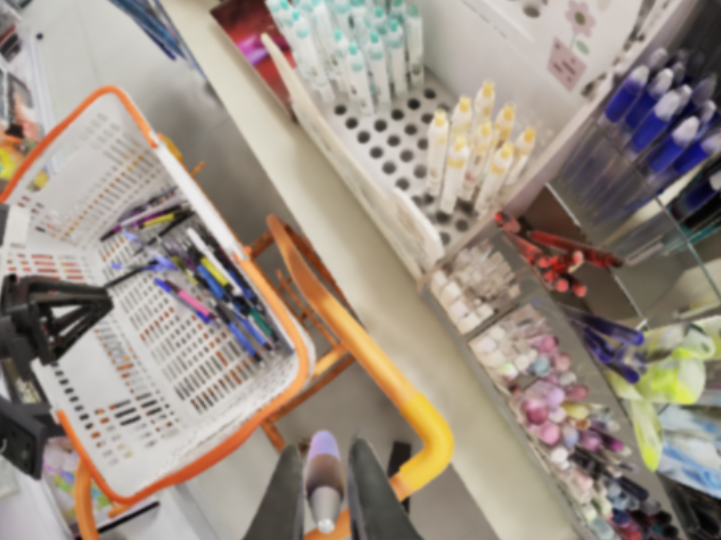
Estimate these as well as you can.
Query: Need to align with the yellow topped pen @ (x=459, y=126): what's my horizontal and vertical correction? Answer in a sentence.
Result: You'd go 91 mm right and 45 mm up.
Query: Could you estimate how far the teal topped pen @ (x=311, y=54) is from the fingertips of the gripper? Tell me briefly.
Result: approx 314 mm
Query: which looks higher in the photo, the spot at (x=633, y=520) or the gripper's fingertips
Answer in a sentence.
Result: In the photo, the gripper's fingertips appear higher than the spot at (x=633, y=520).
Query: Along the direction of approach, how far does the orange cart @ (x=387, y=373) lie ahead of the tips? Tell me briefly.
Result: About 195 mm, forward only.
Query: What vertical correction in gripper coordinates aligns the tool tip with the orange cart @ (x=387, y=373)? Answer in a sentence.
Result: Move the gripper 157 mm down.
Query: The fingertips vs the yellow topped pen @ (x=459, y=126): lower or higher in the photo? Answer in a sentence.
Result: In the photo, the fingertips appear lower than the yellow topped pen @ (x=459, y=126).
